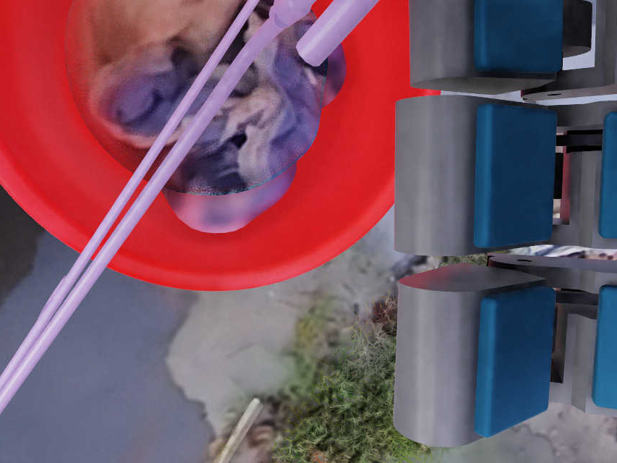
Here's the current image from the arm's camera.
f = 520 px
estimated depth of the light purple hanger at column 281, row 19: 15.6 cm.
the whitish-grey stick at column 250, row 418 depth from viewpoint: 115.5 cm.
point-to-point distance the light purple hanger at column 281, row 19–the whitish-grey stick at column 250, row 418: 111.4 cm.
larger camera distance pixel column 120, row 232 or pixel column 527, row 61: Pixel column 120, row 232.
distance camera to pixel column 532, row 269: 9.8 cm.
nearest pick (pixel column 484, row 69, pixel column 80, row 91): Pixel column 484, row 69.
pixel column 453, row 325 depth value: 7.7 cm.
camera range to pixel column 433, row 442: 7.9 cm.
